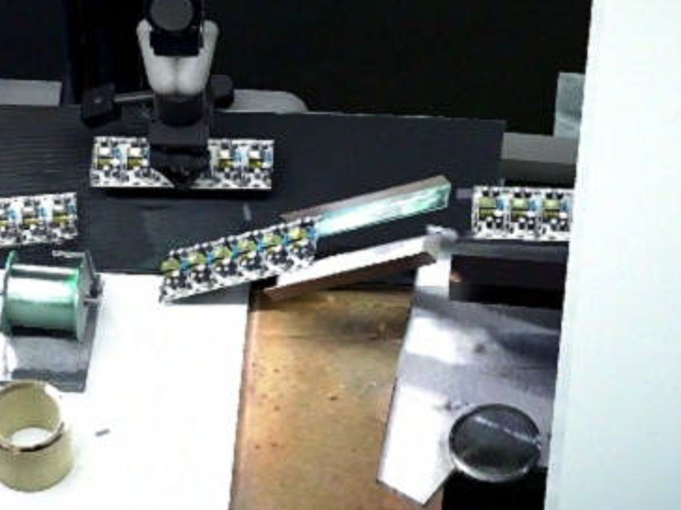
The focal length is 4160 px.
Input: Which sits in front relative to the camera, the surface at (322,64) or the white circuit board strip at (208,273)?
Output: The white circuit board strip at (208,273), I think.
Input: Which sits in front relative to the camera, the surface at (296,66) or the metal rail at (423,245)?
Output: The metal rail at (423,245), I think.
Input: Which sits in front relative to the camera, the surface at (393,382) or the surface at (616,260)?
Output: The surface at (616,260), I think.
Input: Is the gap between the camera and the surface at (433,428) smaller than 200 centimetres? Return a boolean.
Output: False
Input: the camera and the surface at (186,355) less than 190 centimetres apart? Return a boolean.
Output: False
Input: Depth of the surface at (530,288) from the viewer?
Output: Estimated at 429 centimetres.
